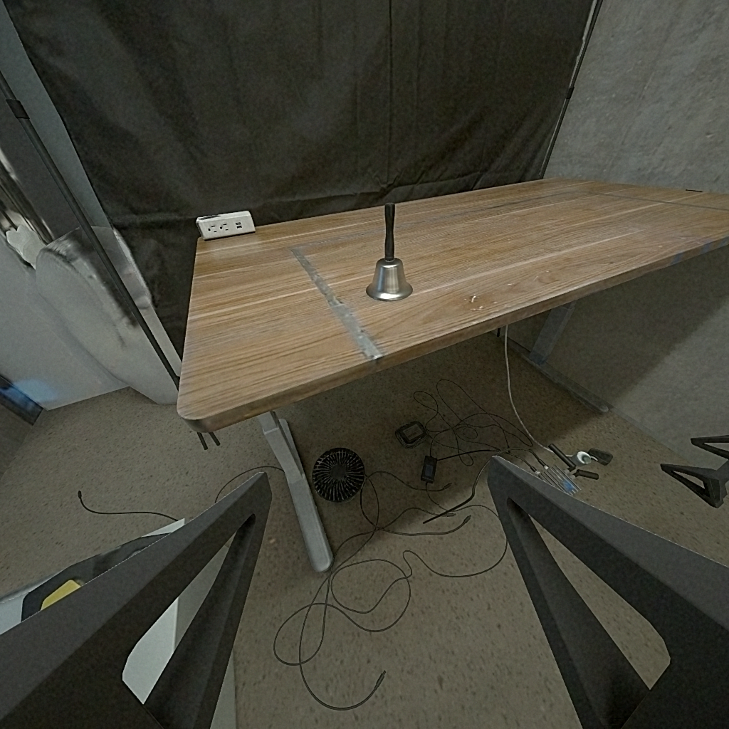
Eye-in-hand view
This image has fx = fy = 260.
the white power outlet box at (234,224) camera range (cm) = 71.8
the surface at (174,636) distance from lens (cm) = 54.3
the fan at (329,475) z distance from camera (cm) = 100.7
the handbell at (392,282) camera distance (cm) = 40.1
